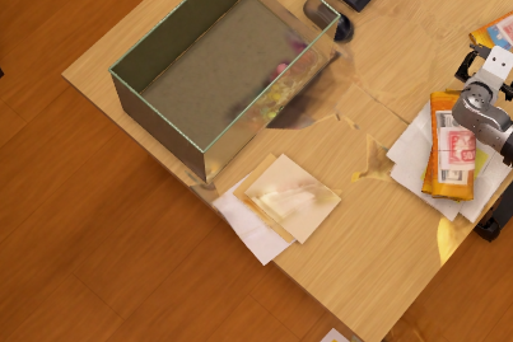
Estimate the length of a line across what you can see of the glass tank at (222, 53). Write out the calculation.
Actual size ~ 26.8 cm
Edge pixels: (175, 7), (278, 107)
Apparent size = sqrt((278 - 175)**2 + (107 - 7)**2) = 144 px
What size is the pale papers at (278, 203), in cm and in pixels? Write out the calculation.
Actual size ~ 17.9 cm
Edge pixels: (240, 237), (311, 176)
Apparent size = sqrt((311 - 240)**2 + (237 - 176)**2) = 94 px
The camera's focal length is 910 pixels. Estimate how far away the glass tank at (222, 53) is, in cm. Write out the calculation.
Depth = focal length * actual size / apparent size = 910 * 26.8 / 144 = 169.4 cm
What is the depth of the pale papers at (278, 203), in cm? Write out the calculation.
Depth = focal length * actual size / apparent size = 910 * 17.9 / 94 = 173.3 cm
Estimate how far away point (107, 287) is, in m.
2.386
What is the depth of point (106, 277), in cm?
239.3
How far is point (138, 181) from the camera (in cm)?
248.7
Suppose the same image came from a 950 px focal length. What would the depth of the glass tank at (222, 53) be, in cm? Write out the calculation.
Depth = focal length * actual size / apparent size = 950 * 26.8 / 144 = 176.8 cm
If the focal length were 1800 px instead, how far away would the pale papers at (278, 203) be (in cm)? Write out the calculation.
Depth = focal length * actual size / apparent size = 1800 * 17.9 / 94 = 342.8 cm
